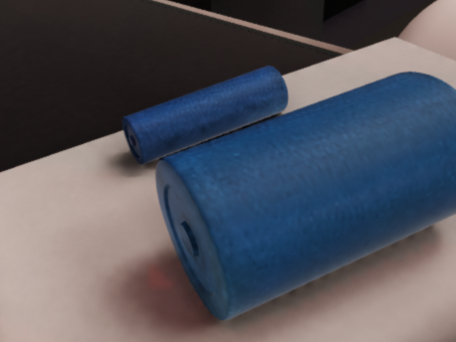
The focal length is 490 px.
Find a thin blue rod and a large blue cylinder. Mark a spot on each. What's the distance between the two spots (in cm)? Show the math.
Thin blue rod: at (199, 119), depth ≈ 14.0 cm
Large blue cylinder: at (396, 183), depth ≈ 8.8 cm
Gap across the image ≈ 3.7 cm
Depth gap = 14.0 - 8.8 = 5.2 cm
Straight-line distance = √(gap across the image² + depth gap²) = √(3.7² + 5.2²) = 6.4 cm
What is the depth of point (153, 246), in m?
0.12
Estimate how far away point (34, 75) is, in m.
0.22
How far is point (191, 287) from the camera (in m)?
0.11
